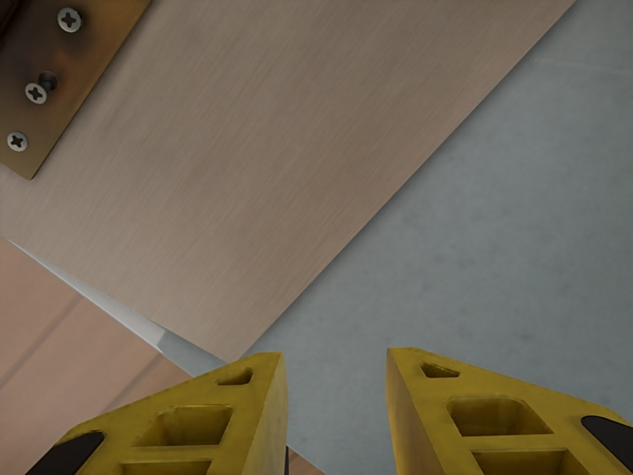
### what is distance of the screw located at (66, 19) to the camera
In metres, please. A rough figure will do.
0.17 m

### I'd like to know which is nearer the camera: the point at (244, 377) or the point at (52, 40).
The point at (244, 377)

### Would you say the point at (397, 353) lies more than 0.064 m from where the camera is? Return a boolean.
True

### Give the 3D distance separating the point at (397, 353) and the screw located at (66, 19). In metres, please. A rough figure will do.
0.16 m

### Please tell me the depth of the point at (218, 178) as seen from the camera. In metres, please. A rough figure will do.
0.21 m

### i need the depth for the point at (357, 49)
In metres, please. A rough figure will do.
0.19 m

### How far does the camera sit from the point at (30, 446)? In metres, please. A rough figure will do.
1.17 m

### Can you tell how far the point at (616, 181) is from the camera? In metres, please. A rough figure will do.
0.23 m

